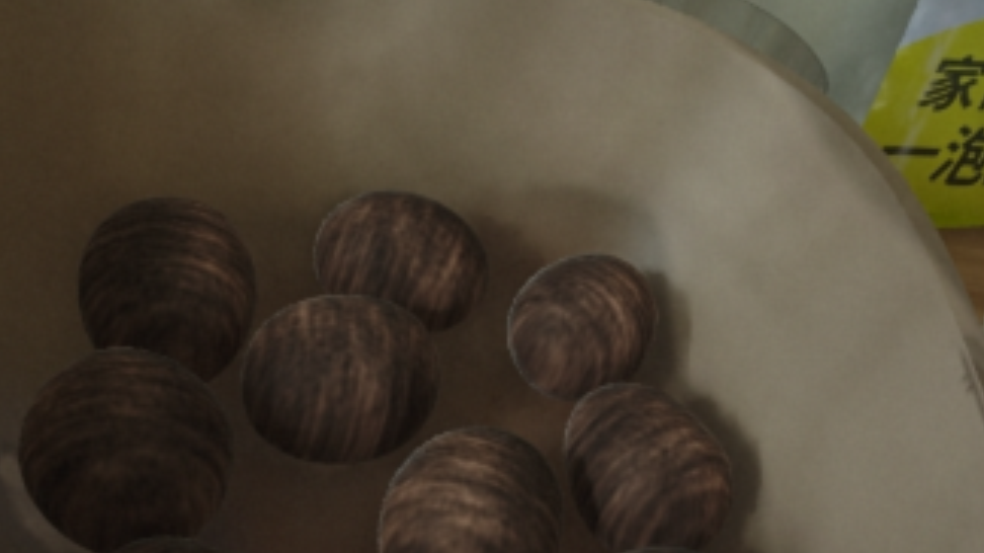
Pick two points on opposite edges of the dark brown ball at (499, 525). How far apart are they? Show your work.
Actual size ≈ 4.2 cm
Edges: (382, 506), (564, 537)
Size in pixels = √((564 - 382)² + (537 - 506)²) = 185 px
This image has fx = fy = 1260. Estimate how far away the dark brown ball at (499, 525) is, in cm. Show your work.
Distance = focal length × actual size / size in pixels = 1260 × 4.2 / 185 = 28.6 cm
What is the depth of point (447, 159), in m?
0.372
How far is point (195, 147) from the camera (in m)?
0.347
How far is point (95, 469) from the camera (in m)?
0.255
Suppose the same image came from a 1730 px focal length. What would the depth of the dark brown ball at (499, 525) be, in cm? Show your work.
Distance = focal length × actual size / size in pixels = 1730 × 4.2 / 185 = 39.3 cm
